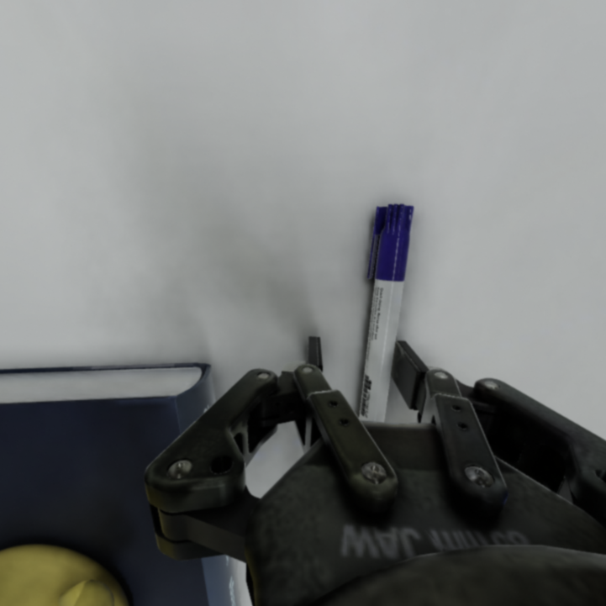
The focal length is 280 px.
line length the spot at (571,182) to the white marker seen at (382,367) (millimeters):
140
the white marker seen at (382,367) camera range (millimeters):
149
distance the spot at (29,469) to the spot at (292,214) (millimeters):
181
